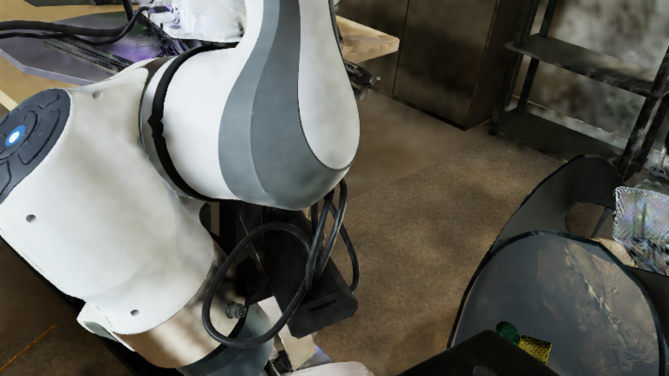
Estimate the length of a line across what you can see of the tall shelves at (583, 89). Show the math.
True size ≈ 64.1 cm
Edge pixels: (507, 61), (664, 119)
Size in pixels = √((664 - 507)² + (119 - 61)²) = 167 px
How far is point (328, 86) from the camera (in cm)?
32.4
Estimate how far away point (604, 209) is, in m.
1.18
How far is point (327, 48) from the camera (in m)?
0.34
